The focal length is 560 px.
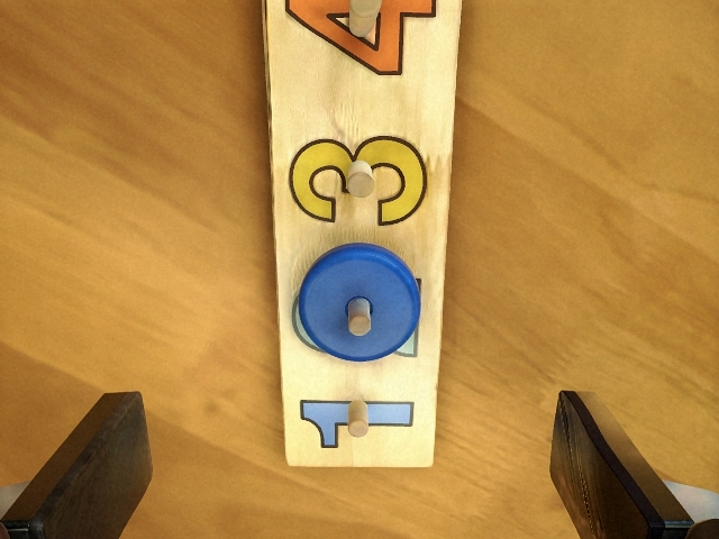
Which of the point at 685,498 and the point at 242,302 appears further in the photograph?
the point at 242,302

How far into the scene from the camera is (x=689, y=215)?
186 mm

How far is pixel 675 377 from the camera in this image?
0.21 m

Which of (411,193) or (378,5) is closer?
(378,5)

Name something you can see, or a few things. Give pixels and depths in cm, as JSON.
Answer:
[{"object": "blue disc", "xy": [401, 310], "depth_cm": 17.4}]

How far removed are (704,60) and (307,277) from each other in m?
0.14

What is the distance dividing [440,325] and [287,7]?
107 millimetres

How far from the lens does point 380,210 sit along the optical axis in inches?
6.84

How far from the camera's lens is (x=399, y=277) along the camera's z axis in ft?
0.56

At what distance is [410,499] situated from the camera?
0.22m

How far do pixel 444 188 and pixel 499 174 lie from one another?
23 mm

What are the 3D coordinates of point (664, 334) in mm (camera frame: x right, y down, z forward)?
(108, 23, 200)

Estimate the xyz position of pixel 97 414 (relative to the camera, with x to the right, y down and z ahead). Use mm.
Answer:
(-49, 27, 105)

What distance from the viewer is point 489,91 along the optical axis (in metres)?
0.17

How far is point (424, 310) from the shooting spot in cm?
18.5

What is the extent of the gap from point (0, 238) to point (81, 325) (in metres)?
0.04

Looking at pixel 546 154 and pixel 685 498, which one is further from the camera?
pixel 546 154

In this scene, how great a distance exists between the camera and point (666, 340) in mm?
201
